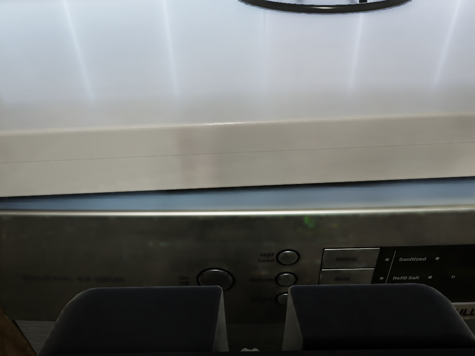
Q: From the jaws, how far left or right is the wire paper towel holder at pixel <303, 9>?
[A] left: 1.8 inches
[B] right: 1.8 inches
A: B
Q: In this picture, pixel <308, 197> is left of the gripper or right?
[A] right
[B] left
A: A
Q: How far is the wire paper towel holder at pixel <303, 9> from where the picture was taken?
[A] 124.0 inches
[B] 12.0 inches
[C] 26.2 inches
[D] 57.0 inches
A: B
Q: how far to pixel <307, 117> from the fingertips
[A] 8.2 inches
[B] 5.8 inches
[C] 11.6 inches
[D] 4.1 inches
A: D
